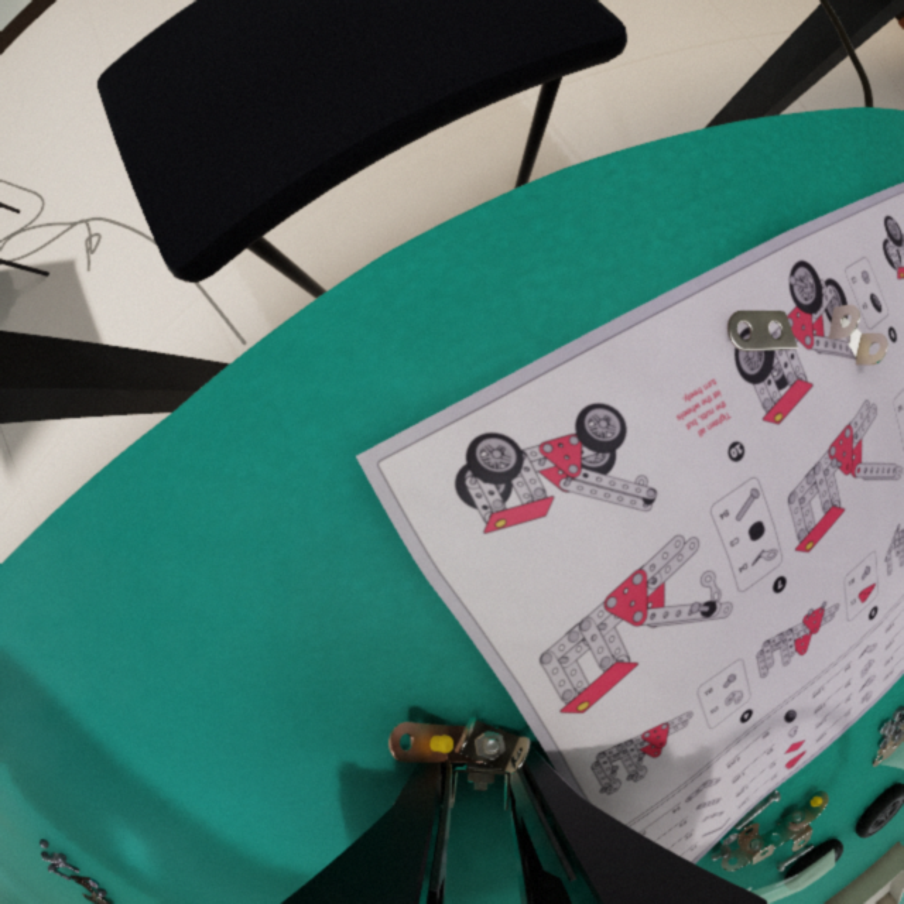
up-down alignment to point 204,242, tool frame = up by 25.0 centimetres
point 204,242 range from camera = 34.4 centimetres
point 31,379 horizontal side vs hand = left
point 355,132 vertical displacement from TCP boresight, wrist camera = up by 34.5 centimetres
